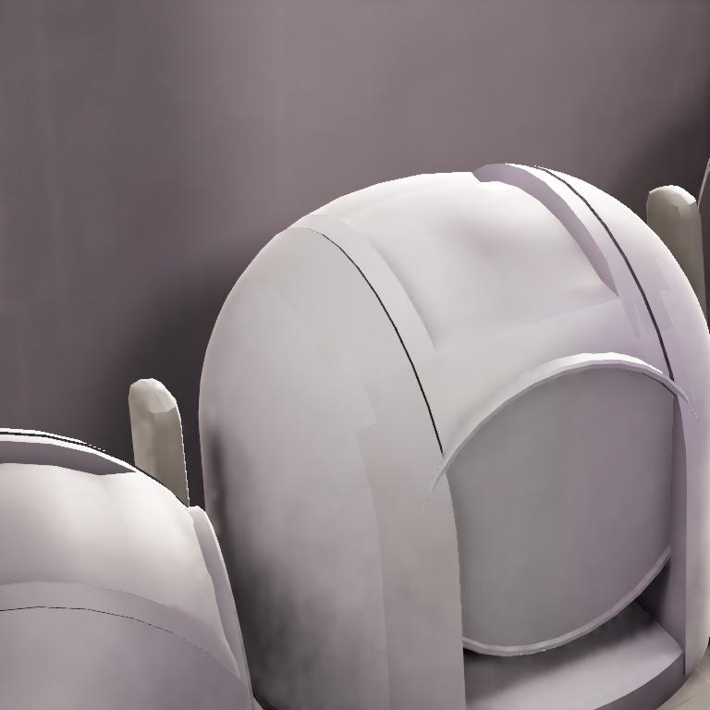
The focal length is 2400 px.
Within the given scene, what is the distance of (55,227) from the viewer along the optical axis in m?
0.565

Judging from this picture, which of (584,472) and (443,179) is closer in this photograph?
(584,472)

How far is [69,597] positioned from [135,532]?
0.090 ft

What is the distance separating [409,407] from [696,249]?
0.360 ft

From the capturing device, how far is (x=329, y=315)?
0.474 metres

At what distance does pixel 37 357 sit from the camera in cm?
57.7

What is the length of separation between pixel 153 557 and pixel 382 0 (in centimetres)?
21.6

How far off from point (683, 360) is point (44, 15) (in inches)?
6.54

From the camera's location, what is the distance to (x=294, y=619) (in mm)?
494

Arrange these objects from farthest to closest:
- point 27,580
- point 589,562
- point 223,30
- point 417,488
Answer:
point 223,30
point 589,562
point 417,488
point 27,580

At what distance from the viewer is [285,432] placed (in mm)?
475

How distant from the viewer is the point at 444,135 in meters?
0.625

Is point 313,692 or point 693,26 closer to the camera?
point 313,692

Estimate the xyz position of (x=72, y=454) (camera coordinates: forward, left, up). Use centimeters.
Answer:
(44.5, 5.2, -1.8)

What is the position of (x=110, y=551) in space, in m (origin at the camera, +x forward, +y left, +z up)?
(0.423, 0.043, -0.035)

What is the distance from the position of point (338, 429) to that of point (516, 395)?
1.39 inches

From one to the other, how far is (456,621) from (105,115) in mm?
158

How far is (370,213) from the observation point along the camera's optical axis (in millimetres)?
502

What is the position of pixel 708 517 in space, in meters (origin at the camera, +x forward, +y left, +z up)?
(0.508, -0.075, -0.034)

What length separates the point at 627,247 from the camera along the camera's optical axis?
19.33 inches

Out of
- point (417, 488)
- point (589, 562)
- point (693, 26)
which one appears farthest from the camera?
point (693, 26)

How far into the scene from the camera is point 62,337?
0.579 metres

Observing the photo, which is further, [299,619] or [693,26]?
[693,26]
